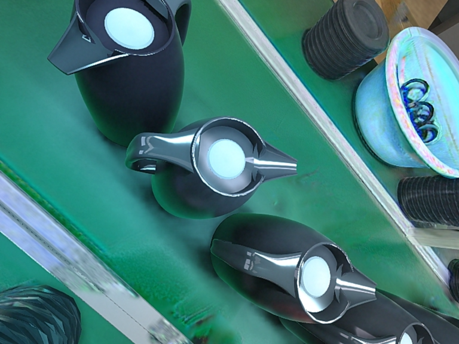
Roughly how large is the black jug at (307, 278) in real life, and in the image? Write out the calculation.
Physical size ≈ 20.5 cm
Endpoints: (215, 232), (359, 304)
Size in the image = √((359 - 215)² + (304 - 232)²) = 161 px
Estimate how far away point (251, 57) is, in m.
0.47
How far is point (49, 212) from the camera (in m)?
0.29
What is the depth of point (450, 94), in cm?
60.2
